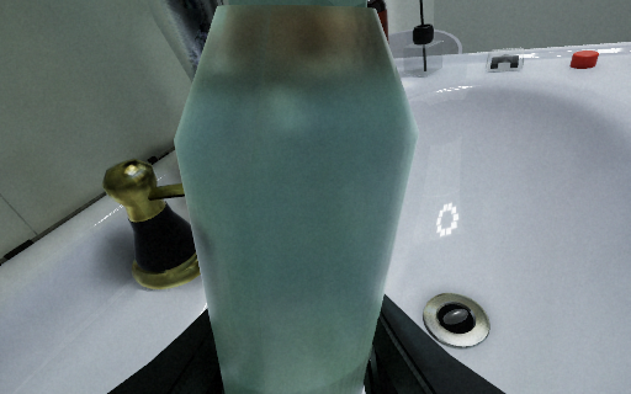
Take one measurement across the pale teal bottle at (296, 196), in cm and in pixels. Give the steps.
Actual size: about 3.5 cm
Edges: (184, 196), (405, 196)
Size in the image = 405 - 184 = 221 px
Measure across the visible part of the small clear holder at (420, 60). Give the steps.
Actual size: about 6.3 cm
Edges: (403, 49), (443, 49)
Size in the image = 443 - 403 = 40 px
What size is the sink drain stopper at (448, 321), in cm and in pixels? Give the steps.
Actual size: about 6.4 cm
Edges: (423, 321), (489, 321)
Size in the image = 489 - 423 = 66 px
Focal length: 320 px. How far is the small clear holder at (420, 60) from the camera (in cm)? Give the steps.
Distance = focal length * actual size / size in the image = 320 * 6.3 / 40 = 50.4 cm
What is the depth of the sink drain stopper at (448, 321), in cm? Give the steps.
Distance = focal length * actual size / size in the image = 320 * 6.4 / 66 = 31.0 cm
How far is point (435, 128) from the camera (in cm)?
47.2
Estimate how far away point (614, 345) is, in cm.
23.9
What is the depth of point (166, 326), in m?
0.217
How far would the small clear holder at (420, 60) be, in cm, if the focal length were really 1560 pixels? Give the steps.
Distance = focal length * actual size / size in the image = 1560 * 6.3 / 40 = 245.7 cm
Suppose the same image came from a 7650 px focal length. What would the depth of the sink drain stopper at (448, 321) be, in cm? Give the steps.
Distance = focal length * actual size / size in the image = 7650 * 6.4 / 66 = 741.8 cm
